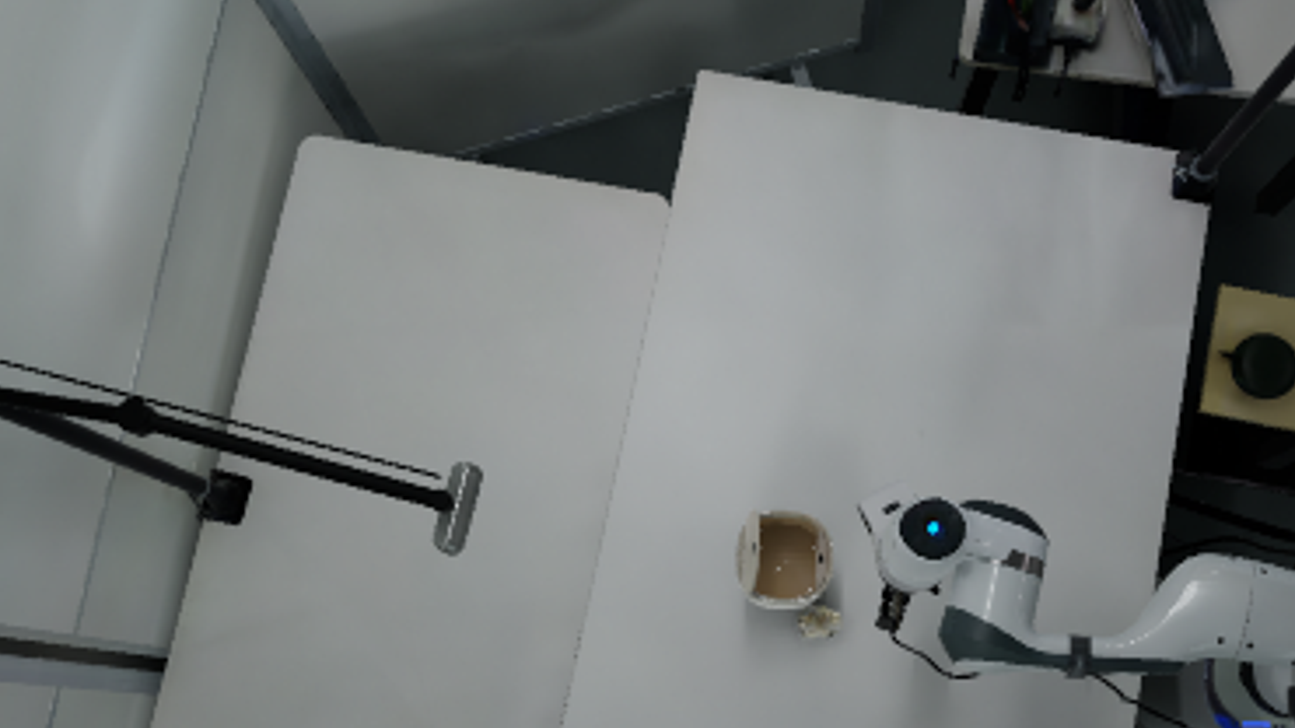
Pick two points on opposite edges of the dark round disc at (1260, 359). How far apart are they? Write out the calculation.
Real span ~ 10.3 cm
Endpoints: (1249, 336), (1280, 398)
Apparent span = sqrt((1280 - 1249)**2 + (398 - 336)**2) = 69 px
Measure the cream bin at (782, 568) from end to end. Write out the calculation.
Real span ~ 13.6 cm
Endpoints: (735, 558), (832, 558)
Apparent span = 832 - 735 = 97 px
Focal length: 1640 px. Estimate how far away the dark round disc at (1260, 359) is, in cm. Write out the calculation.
Depth = focal length * real span / apparent span = 1640 * 10.3 / 69 = 244.8 cm
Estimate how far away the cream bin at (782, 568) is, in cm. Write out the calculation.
Depth = focal length * real span / apparent span = 1640 * 13.6 / 97 = 229.9 cm
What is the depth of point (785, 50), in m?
3.218
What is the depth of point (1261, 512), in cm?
312.5
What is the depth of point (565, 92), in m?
3.118
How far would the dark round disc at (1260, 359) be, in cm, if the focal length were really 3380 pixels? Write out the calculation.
Depth = focal length * real span / apparent span = 3380 * 10.3 / 69 = 504.6 cm
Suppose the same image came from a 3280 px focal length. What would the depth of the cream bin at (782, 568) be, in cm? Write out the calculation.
Depth = focal length * real span / apparent span = 3280 * 13.6 / 97 = 459.9 cm
